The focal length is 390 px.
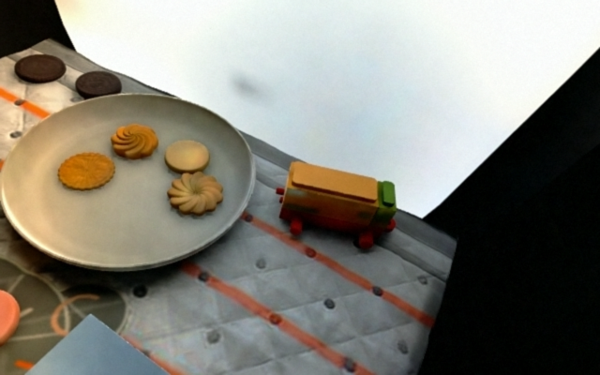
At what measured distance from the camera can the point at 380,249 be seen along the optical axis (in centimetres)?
35.4

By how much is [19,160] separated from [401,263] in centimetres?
33.1

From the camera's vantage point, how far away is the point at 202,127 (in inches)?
15.73

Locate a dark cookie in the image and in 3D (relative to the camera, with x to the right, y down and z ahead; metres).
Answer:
(47, 64), at (-0.268, -0.131, 0.417)

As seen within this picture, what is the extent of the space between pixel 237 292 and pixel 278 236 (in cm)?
6.3

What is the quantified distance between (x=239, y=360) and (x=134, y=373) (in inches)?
3.35

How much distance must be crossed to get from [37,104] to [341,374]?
373mm

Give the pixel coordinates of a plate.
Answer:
[120, 210]

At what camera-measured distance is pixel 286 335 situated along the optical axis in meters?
0.284

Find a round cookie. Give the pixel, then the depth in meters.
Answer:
(89, 175), 0.334 meters

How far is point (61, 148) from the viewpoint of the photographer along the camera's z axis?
1.150 feet

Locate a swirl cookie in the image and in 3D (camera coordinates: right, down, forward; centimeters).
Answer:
(143,143), at (-14.2, -4.0, 35.9)

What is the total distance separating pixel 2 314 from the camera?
248mm

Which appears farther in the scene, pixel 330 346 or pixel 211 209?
pixel 211 209

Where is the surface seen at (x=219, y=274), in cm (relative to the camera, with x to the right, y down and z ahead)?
(-6.3, 6.8, 30.8)

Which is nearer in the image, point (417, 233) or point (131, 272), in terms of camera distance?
point (131, 272)

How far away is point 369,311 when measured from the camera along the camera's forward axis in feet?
1.020

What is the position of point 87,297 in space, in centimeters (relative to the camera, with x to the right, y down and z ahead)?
(-14.8, 7.7, 27.4)

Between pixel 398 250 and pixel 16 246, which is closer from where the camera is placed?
pixel 16 246

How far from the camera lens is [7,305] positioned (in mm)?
252

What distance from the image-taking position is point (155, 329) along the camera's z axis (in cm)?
26.8
